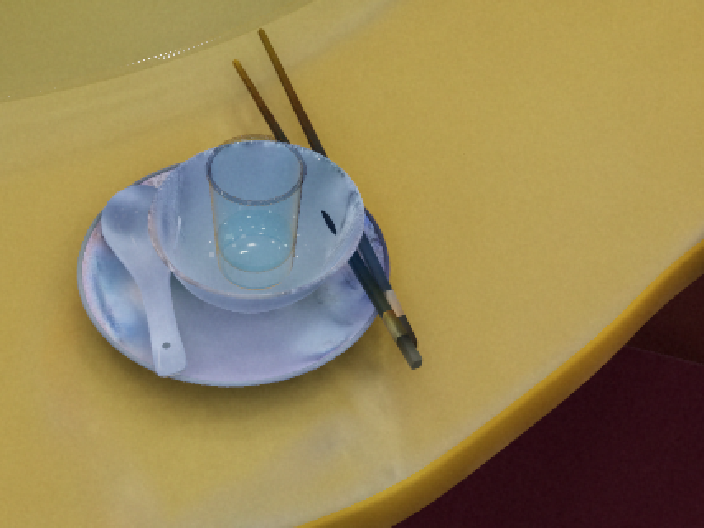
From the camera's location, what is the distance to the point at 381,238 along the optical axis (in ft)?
2.598

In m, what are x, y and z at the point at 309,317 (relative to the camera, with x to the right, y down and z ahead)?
(-0.023, 0.029, 0.775)

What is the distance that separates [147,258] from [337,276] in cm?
10.3

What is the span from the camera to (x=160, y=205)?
76.5 centimetres

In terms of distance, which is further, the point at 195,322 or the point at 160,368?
the point at 195,322

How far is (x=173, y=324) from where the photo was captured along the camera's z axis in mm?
736

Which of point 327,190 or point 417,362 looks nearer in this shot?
point 417,362

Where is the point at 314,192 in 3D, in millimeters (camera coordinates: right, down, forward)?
(-21, -39, 796)

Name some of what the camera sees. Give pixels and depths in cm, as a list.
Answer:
- chopsticks (368,287): 75.2 cm
- drinking glass (243,221): 73.3 cm
- white spoon (121,235): 78.7 cm

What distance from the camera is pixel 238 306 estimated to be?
0.737 meters

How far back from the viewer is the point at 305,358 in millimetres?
745

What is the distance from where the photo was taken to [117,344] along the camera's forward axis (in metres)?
0.733

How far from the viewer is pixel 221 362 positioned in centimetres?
74.9

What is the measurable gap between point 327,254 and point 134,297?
10.6 centimetres

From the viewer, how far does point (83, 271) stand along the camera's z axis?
767mm

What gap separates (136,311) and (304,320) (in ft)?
0.294

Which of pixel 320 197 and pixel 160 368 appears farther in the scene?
pixel 320 197

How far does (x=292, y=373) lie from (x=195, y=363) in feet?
0.178
